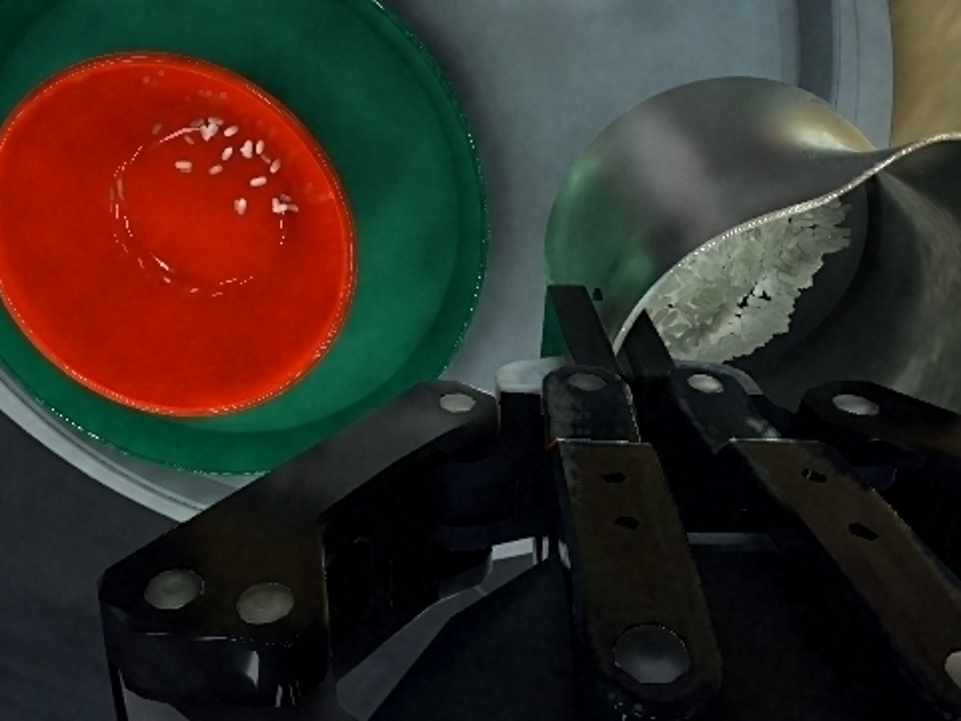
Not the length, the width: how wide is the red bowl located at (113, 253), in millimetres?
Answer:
111
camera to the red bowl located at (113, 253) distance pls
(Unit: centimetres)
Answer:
29.7
